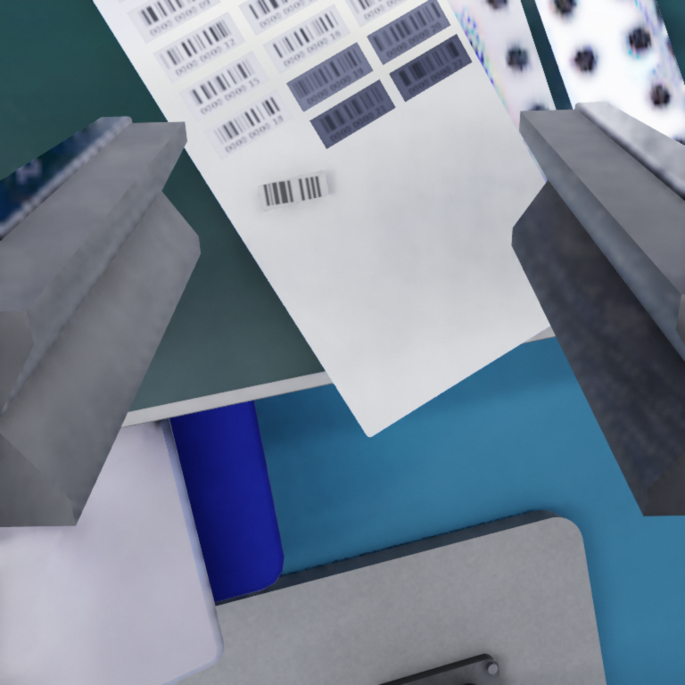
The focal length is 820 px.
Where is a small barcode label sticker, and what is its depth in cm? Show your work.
Position in the image: (298, 193)
Opposite edges: (260, 198), (327, 182)
Apparent span = √((327 − 260)² + (198 − 182)²) = 69 px
Physical span ≈ 1.8 cm
Distance = focal length × physical span ÷ apparent span = 820 × 1.8 ÷ 69 = 21.4 cm
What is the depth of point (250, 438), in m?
0.572
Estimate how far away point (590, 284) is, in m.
0.088
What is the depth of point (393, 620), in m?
0.764
